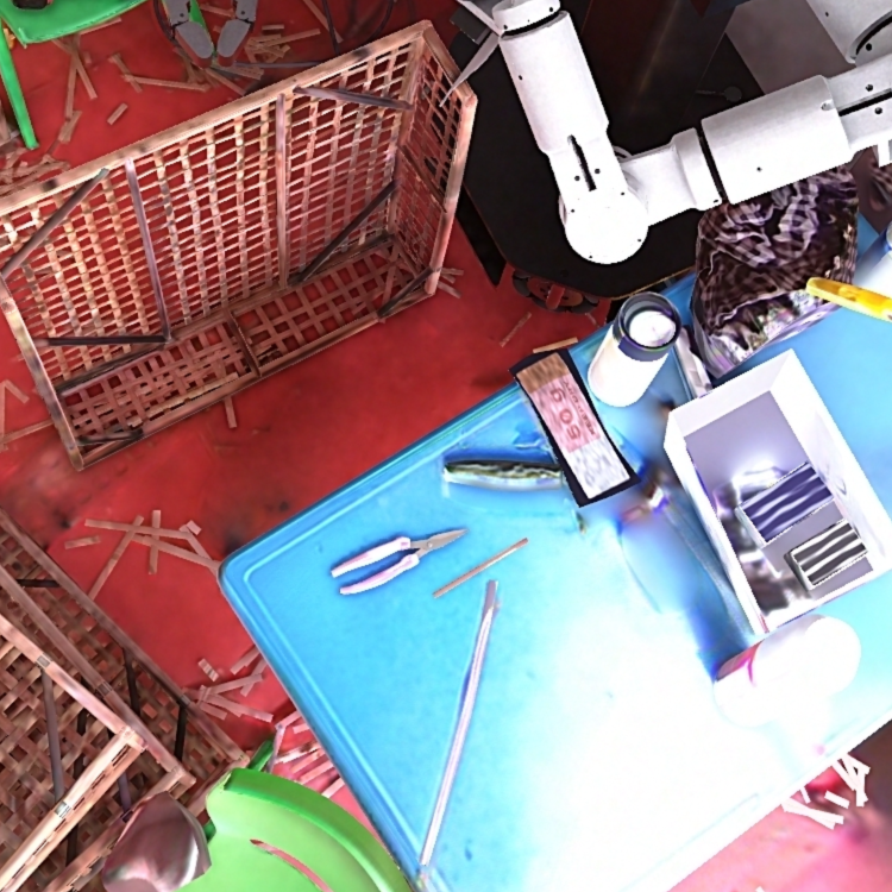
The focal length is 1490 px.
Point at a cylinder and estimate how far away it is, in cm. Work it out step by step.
Location: (776, 661)
Endpoints: (771, 633), (803, 706)
Span in the image = sqrt((803 - 771)**2 + (706 - 633)**2) = 80 px
Real span ~ 8.4 cm
Distance = focal length * real span / span in the image = 1490 * 8.4 / 80 = 156.4 cm
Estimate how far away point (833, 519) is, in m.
1.905
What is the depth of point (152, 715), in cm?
219.4
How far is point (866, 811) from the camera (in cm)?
225.3
